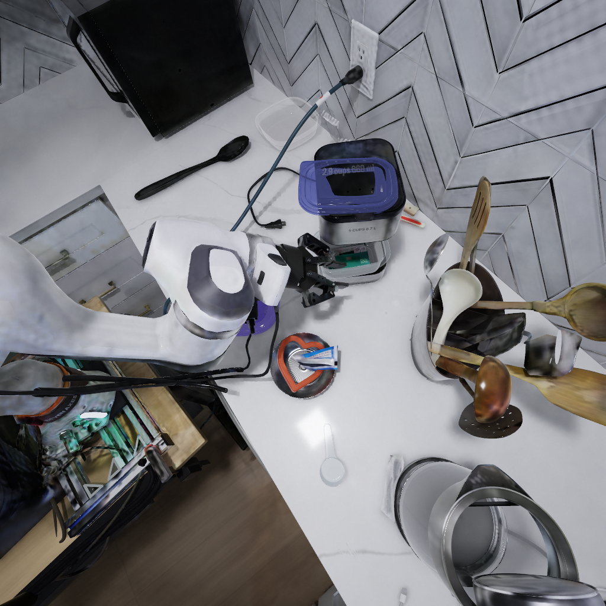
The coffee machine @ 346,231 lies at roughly 51.9 centimetres from the camera.
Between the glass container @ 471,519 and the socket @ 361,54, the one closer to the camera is the glass container.
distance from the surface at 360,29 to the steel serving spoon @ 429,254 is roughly 48.3 centimetres
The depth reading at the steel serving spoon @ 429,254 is 45.7 centimetres.
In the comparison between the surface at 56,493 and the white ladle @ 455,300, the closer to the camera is the white ladle @ 455,300.
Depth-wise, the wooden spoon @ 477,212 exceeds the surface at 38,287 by 17.9 centimetres.
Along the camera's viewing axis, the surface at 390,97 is 64.2 centimetres out.
